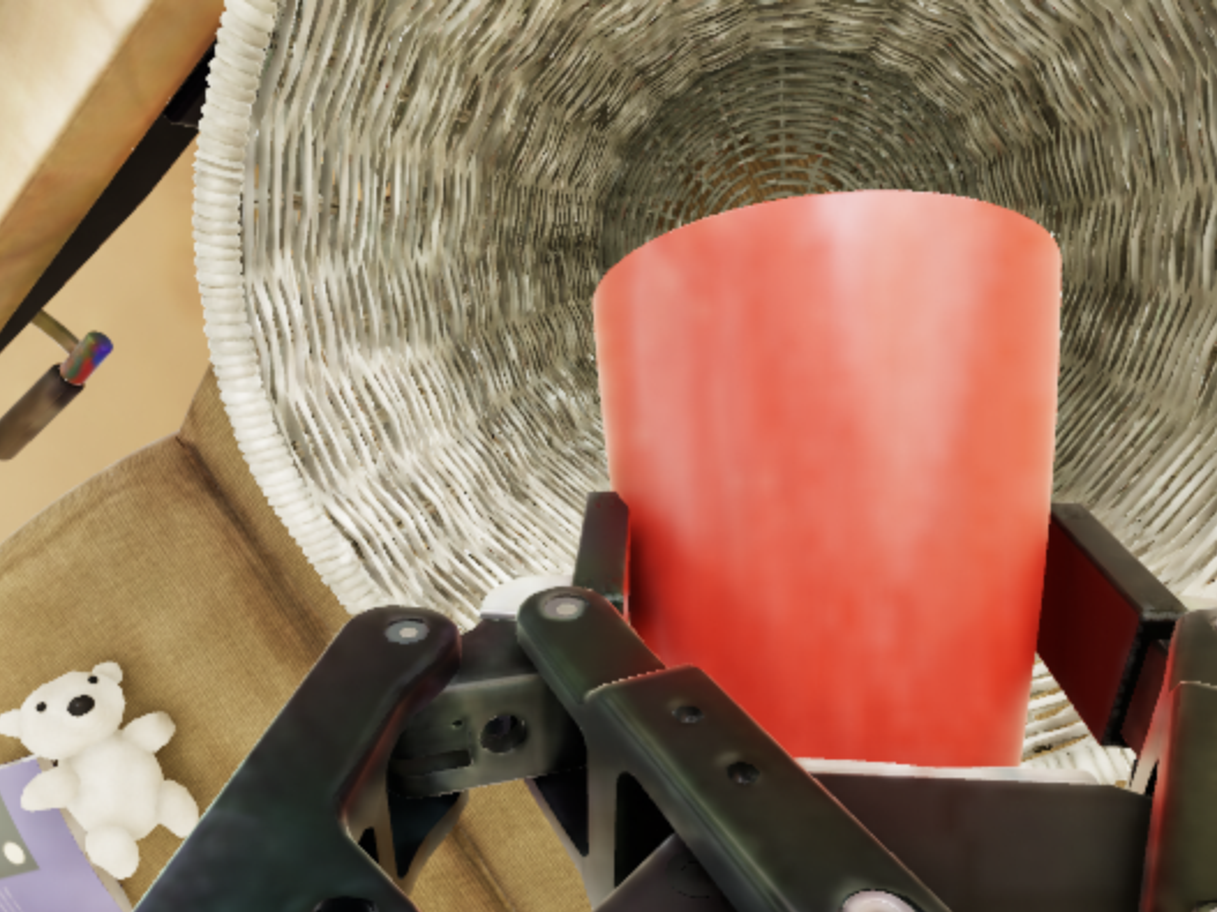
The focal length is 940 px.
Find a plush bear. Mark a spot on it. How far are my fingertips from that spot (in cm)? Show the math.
Where the fingertips would meet: at (817, 534), depth ~ 16.4 cm
Plush bear: at (86, 709), depth ~ 60.4 cm
Forward = object depth - fingertip depth = 60.4 - 16.4 = 44.0 cm
Right of the fingertips ~ -35.8 cm
Down from the fingertips ~ 10.4 cm
Straight-line distance = sqrt(forward**2 + right**2 + down**2) = sqrt(44.0**2 + (-35.8)**2 + 10.4**2) = 57.7 cm
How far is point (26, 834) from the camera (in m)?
0.705
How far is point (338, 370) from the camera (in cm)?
27.4
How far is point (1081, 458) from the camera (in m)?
0.312
